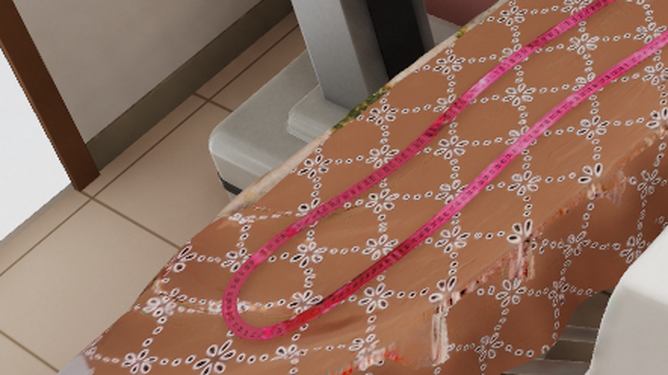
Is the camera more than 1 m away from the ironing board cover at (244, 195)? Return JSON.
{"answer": true}
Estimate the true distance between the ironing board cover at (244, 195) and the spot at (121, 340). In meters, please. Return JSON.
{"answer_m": 0.23}
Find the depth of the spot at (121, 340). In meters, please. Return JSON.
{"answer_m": 1.61}
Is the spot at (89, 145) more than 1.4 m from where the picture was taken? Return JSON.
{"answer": true}
